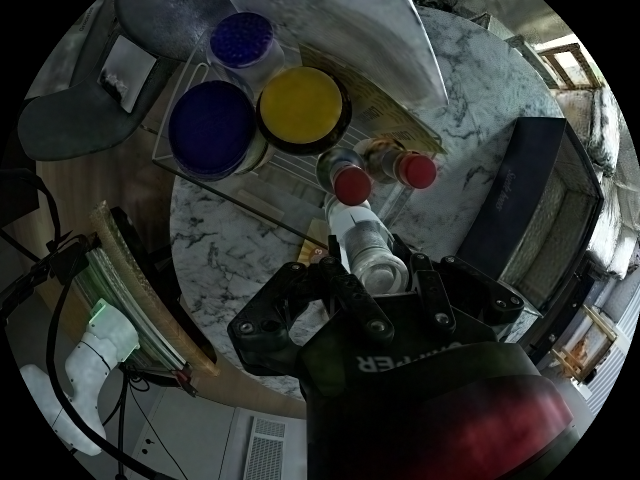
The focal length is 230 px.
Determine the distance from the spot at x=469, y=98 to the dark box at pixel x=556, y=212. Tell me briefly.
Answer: Straight line: 37.0 centimetres.
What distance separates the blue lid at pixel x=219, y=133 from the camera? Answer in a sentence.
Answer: It's about 16.7 centimetres away.
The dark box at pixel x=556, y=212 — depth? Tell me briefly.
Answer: Somewhere near 32.2 centimetres.
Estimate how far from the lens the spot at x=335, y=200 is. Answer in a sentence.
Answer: It's about 23.8 centimetres away.
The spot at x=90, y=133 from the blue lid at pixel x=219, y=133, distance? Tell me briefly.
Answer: Somewhere around 72.8 centimetres.
